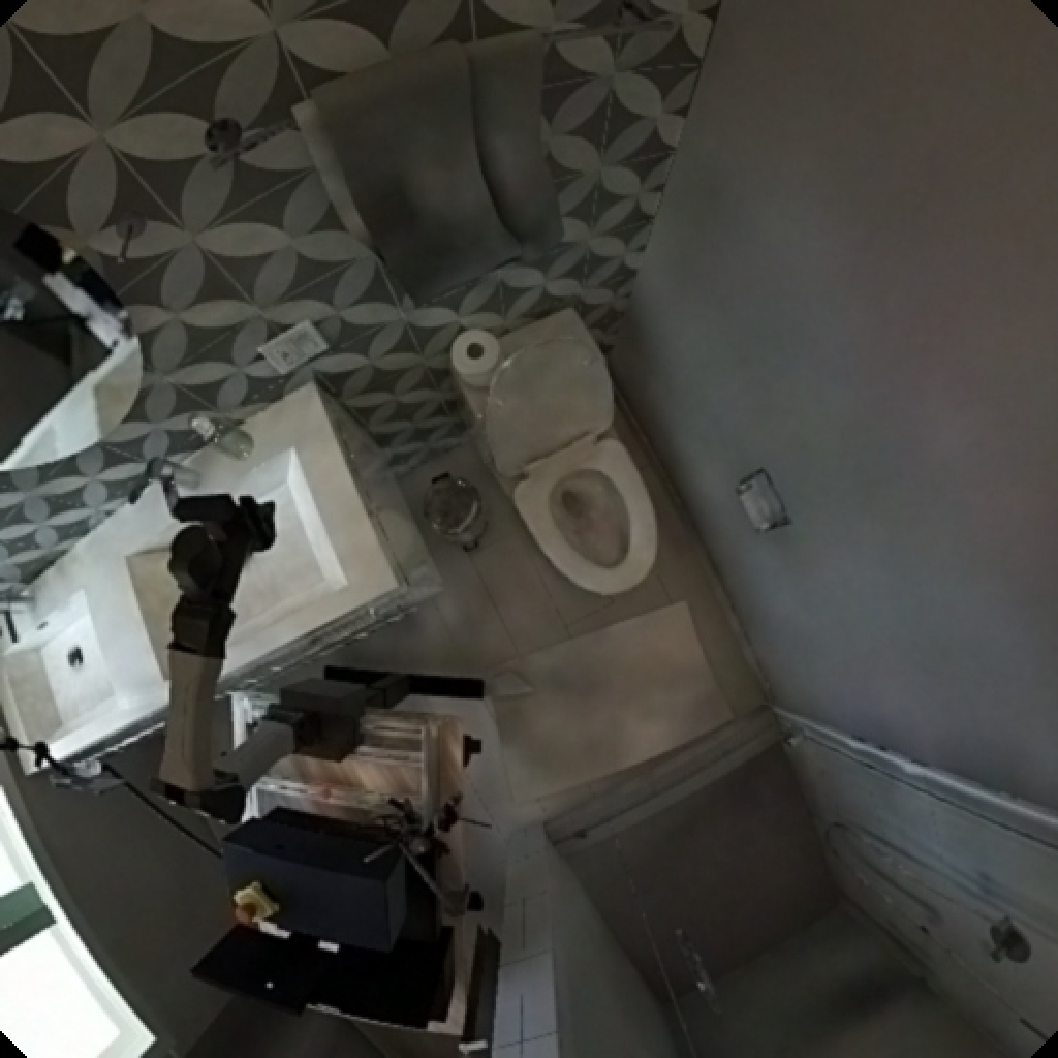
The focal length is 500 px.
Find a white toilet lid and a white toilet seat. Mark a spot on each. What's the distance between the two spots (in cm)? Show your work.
White toilet lid: at (550, 370), depth ≈ 115.1 cm
White toilet seat: at (556, 548), depth ≈ 142.4 cm
Difference in the image plane ≈ 43.1 cm
Depth difference = 142.4 - 115.1 = 27.3 cm
Distance = √(difference in the image plane² + depth difference²) = √(43.1² + 27.3²) = 51.0 cm
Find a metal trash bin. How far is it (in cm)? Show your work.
Pixel: (463, 519)
Opposite edges: (442, 533), (474, 485)
Apparent size = √((474 - 442)² + (533 - 485)²) = 58 px
Real size ≈ 18.2 cm
Depth = focal length × real size / apparent size = 500 × 18.2 / 58 = 156.9 cm
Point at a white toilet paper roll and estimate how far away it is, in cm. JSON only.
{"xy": [486, 362], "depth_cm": 111.2}
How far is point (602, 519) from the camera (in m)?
1.552
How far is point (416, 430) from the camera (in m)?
1.566
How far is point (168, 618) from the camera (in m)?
0.997
